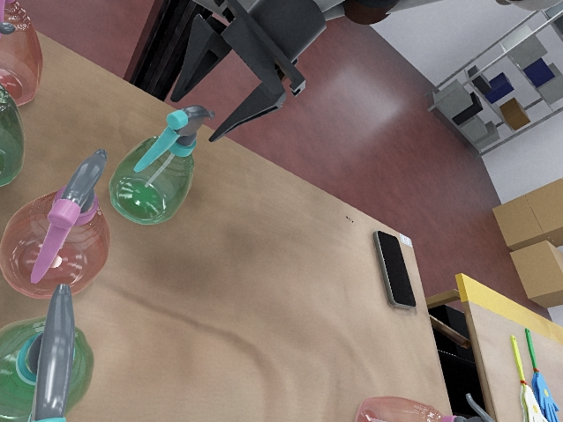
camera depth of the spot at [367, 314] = 0.615 m
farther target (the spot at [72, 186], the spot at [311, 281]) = the spot at [311, 281]
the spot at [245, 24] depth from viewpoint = 0.275 m
